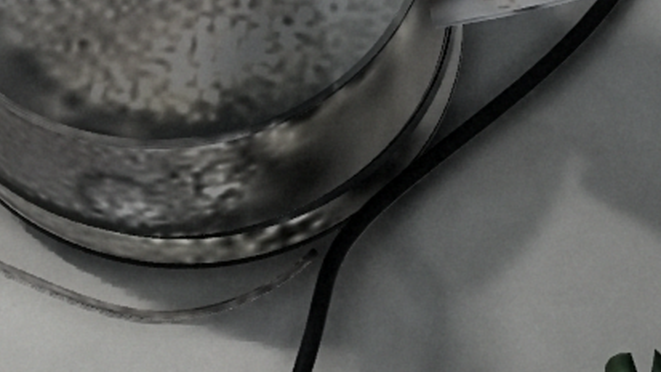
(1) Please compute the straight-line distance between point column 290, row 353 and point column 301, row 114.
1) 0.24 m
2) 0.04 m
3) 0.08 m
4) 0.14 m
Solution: 3
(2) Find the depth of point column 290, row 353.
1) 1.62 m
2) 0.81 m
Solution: 1
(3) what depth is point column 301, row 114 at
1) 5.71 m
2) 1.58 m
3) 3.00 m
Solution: 2
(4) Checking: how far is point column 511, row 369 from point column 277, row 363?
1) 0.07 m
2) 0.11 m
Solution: 1
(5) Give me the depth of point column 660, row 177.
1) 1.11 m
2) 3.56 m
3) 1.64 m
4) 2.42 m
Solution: 3
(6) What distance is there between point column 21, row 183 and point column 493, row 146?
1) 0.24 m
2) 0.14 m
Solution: 2
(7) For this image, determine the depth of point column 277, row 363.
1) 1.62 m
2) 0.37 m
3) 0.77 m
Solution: 1
